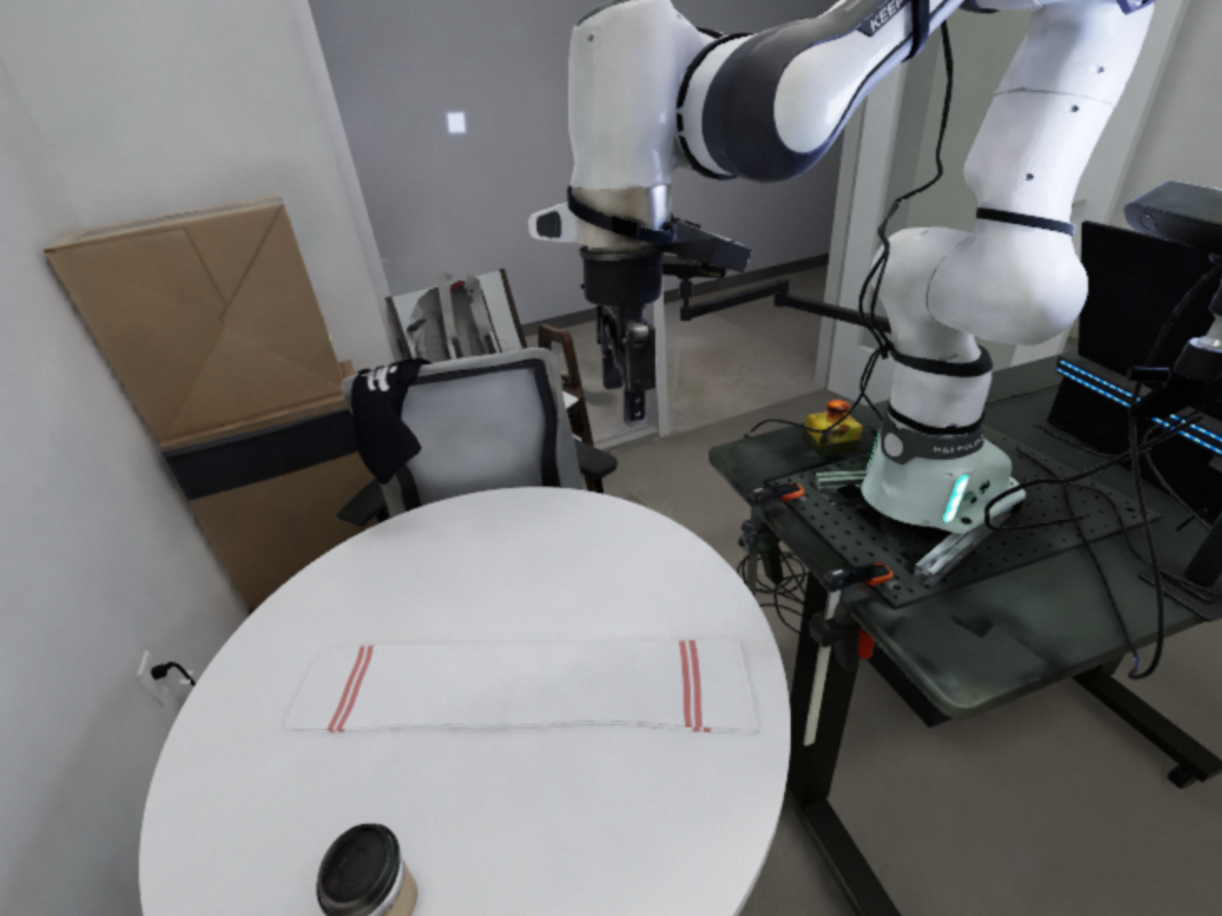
**Depth-wise, which is further back, the white towel or the tall cardboard box?**
the tall cardboard box

**Does the white towel fit in 20 cm of space side to side?**
yep

**How long is the white towel at its longest point, in centimetres?**
66.7 cm

